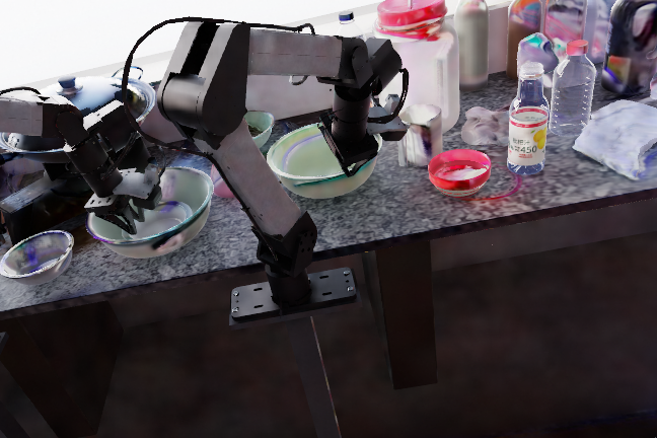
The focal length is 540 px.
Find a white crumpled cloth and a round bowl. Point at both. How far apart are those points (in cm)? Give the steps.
White crumpled cloth: at (631, 135), depth ≈ 100.6 cm
Round bowl: at (22, 261), depth ≈ 109.9 cm
Gap in the image plane ≈ 120.1 cm
Depth gap = 109.9 - 100.6 = 9.3 cm
Total distance = √(gap in the image plane² + depth gap²) = √(120.1² + 9.3²) = 120.5 cm
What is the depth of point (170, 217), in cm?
115.3
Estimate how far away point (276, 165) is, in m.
1.138
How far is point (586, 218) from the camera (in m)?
1.690
